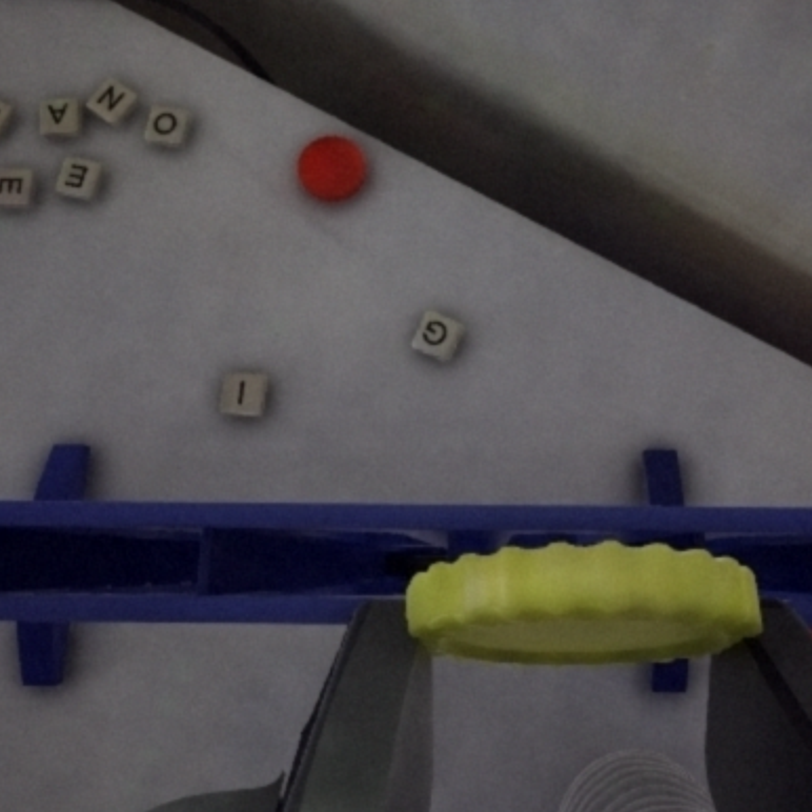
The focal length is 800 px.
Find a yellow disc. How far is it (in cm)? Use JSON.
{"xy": [634, 604], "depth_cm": 6.1}
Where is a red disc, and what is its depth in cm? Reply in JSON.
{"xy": [327, 177], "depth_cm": 38.4}
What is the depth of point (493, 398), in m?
0.37
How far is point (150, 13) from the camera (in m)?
0.59
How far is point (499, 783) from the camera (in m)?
0.33
